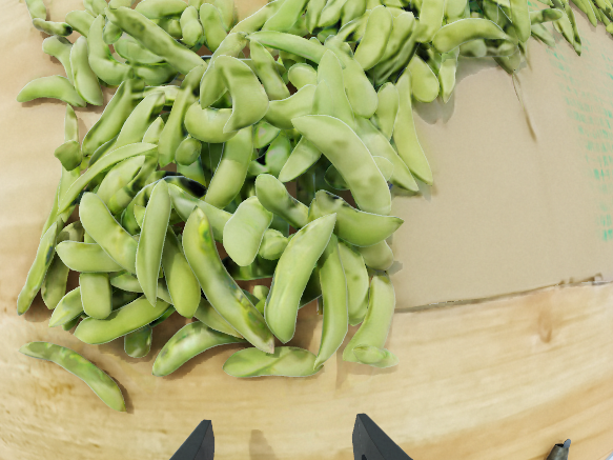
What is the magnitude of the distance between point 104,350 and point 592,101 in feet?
1.204

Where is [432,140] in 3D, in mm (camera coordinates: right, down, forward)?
(66, -47, 169)

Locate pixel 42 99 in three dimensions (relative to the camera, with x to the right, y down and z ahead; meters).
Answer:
(-0.158, -0.084, 0.156)

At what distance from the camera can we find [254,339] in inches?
5.14

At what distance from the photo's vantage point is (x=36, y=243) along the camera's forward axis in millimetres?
145

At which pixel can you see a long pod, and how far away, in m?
(262, 338), 0.131 m

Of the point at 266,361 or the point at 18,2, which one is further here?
the point at 18,2

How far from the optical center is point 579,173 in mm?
180

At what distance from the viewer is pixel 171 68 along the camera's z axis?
0.152 m

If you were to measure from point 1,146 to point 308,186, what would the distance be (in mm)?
191

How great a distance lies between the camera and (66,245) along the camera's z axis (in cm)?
11.7

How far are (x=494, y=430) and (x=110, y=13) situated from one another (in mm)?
312

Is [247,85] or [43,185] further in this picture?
[43,185]

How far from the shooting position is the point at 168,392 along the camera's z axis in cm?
14.2

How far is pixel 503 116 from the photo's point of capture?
17.7cm

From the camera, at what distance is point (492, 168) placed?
0.559 feet

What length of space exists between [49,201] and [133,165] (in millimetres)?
70

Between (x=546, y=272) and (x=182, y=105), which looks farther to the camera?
(x=546, y=272)

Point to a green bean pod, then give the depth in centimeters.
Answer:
(276,361), 14.2 centimeters
